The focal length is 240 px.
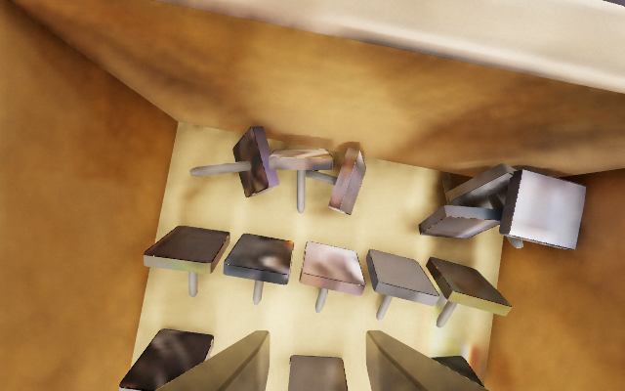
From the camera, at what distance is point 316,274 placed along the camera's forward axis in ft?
0.219

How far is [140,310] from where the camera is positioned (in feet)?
0.256

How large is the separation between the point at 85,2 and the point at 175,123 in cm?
5.2

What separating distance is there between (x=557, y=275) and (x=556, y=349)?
0.064 ft

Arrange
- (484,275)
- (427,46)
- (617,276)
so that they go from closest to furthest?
(427,46) → (617,276) → (484,275)

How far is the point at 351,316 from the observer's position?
3.24 inches

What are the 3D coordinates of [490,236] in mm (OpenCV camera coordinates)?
(64, 15, 87)

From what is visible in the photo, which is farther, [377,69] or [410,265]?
[410,265]

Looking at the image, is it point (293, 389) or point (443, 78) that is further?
point (293, 389)

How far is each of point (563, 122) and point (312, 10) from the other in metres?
0.047

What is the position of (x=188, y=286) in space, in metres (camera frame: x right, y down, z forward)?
(-0.040, 0.029, 0.077)

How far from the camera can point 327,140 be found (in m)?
0.075

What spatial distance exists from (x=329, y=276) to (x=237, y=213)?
3.8 centimetres

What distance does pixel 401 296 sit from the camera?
68mm

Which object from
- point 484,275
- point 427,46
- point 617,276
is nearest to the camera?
point 427,46

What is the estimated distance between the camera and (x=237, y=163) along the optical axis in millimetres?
72

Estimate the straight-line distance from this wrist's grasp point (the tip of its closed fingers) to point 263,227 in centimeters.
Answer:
4.1

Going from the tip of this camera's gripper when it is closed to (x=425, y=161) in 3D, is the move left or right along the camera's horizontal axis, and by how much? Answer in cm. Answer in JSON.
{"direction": "right", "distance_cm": 3.6}

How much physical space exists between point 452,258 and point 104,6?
106 mm

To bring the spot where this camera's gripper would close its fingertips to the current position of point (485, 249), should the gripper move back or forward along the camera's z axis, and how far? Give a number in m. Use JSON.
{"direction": "forward", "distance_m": 0.017}

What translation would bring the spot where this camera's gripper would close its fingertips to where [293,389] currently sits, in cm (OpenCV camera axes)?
(-0.7, 1.2, 0.1)

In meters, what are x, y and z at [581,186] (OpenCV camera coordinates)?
(0.072, -0.002, 0.064)

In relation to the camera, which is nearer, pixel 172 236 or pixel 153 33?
pixel 153 33

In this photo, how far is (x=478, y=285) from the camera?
7.4cm

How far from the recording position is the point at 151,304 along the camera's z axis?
79 millimetres

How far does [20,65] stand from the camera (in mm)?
37
